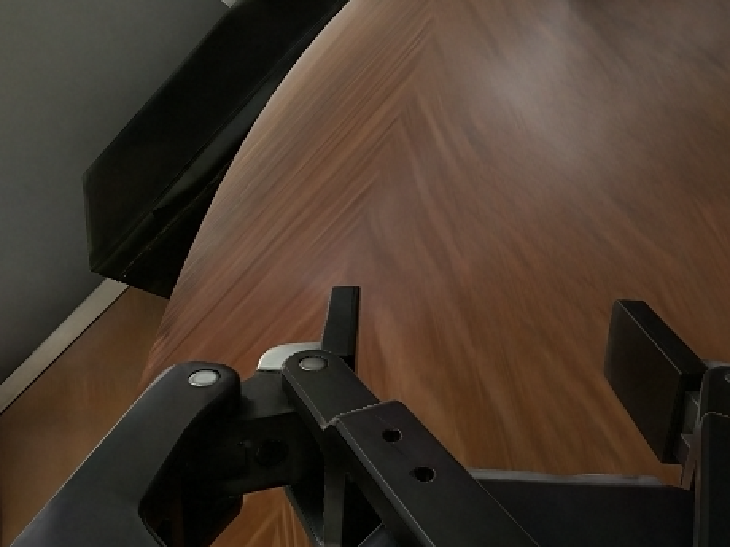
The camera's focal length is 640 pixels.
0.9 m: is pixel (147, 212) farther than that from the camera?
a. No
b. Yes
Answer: b
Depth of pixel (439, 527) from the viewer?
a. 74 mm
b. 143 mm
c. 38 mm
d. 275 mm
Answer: a
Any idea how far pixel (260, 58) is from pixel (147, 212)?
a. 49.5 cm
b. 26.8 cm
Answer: a
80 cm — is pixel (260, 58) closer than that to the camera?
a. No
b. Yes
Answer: a
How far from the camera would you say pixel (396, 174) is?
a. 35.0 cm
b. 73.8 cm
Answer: a
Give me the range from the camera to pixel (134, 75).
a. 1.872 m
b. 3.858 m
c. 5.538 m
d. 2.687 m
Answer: a
